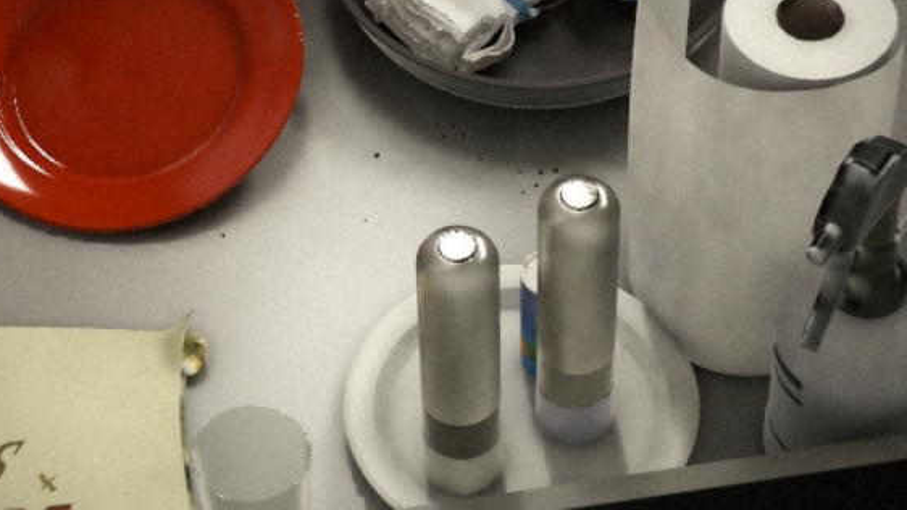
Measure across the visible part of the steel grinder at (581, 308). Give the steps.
Physical size: about 4.9 cm
Edges: (537, 308), (616, 309)
Size in the image = sqrt((616 - 537)^2 + (309 - 308)^2) = 79 px
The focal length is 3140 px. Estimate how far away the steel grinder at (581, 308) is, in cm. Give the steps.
Depth = focal length * physical size / size in the image = 3140 * 4.9 / 79 = 194.8 cm
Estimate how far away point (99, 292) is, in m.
2.128
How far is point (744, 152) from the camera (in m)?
1.894
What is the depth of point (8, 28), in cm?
224.2
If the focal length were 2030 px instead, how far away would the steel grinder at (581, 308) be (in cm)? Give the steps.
Depth = focal length * physical size / size in the image = 2030 * 4.9 / 79 = 125.9 cm
